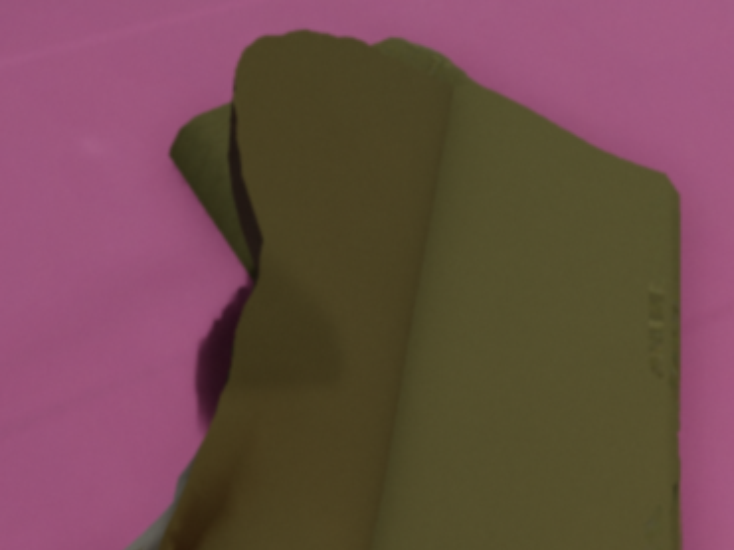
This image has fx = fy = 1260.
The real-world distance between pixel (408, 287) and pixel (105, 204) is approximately 82mm.
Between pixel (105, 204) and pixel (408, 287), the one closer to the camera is pixel (408, 287).
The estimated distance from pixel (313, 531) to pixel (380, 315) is 49mm.
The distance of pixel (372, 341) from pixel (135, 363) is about 57mm.
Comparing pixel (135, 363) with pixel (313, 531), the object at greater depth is pixel (135, 363).
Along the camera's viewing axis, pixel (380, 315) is 242mm out.
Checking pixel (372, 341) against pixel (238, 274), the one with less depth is pixel (372, 341).
